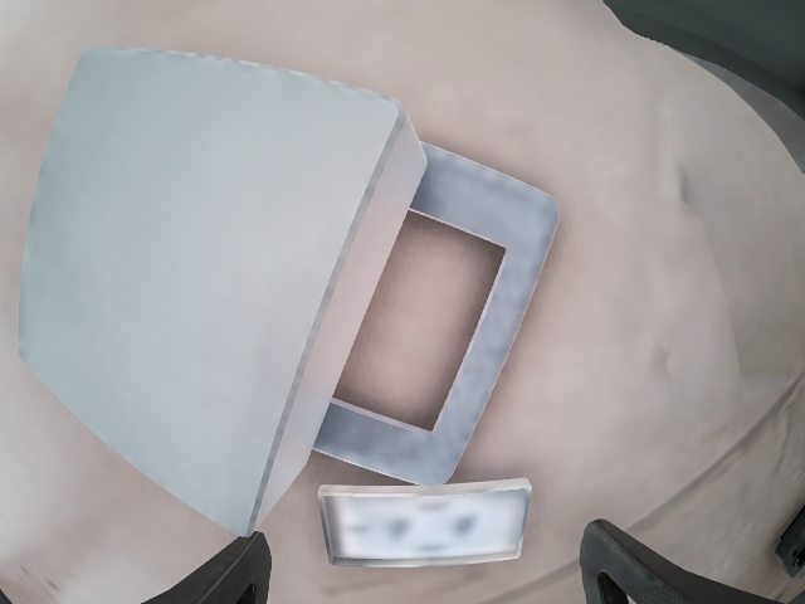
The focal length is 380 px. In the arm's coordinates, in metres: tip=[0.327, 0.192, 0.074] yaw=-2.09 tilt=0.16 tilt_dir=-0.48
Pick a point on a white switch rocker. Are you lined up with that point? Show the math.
White switch rocker: at (372, 521)
Going straight down, the gripper lands at: (426, 515)
Gap right in the picture ≈ -0.016 m
Gap up in the picture ≈ -0.002 m
Picture right, in the arm's axes = (cos(yaw), sin(yaw)) = (cos(-2.09), sin(-2.09)) = (-0.496, -0.868)
Picture up, in the arm's axes = (-sin(yaw), cos(yaw)) = (0.868, -0.496)
Move = gap right · picture right + gap up · picture up = -0.016 · (-0.496, -0.868) + (-0.002) · (0.868, -0.496) = (0.006, 0.015) m
Target = tip + move = (0.327, 0.192) + (0.006, 0.015) = (0.333, 0.207) m
Length of the move = √(0.006² + 0.015²) = 0.016 m
Lined up (within 0.02 m)? 0.016 < 0.02, so yes
